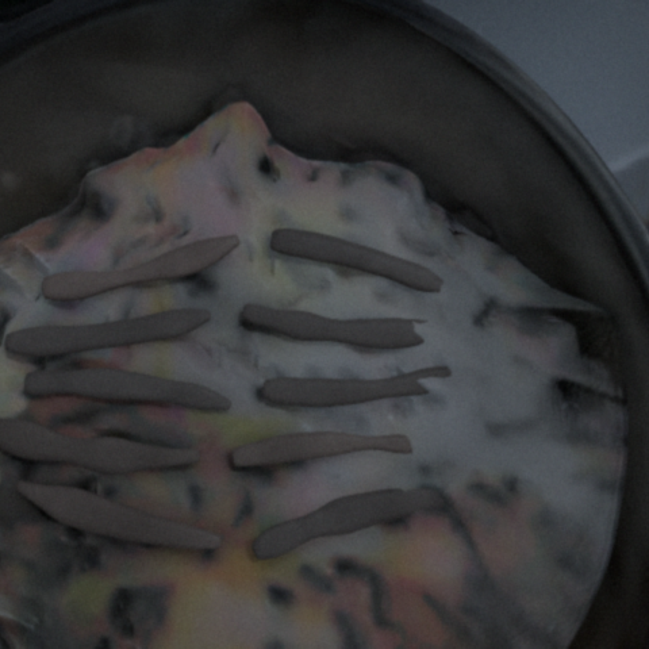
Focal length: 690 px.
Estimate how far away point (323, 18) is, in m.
0.289
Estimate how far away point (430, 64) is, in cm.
28.4
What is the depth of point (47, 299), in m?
0.319
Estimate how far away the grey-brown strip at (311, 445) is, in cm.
30.5
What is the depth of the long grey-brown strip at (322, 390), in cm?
30.8
